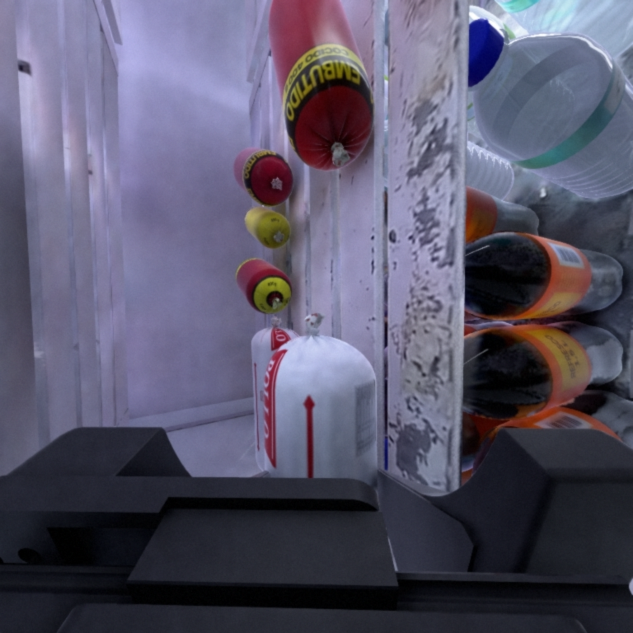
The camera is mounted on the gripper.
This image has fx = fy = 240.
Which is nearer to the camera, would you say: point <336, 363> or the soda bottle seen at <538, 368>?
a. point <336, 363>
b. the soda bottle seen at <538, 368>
a
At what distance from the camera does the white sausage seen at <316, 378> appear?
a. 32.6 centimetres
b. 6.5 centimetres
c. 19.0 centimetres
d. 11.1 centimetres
d
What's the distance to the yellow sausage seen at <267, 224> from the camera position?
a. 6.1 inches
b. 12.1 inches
b
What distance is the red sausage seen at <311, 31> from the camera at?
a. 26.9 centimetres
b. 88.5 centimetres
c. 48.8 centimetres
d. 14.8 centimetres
d
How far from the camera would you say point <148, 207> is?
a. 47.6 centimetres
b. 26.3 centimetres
a
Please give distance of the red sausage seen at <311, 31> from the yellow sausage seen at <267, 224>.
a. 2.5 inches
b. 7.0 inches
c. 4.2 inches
b
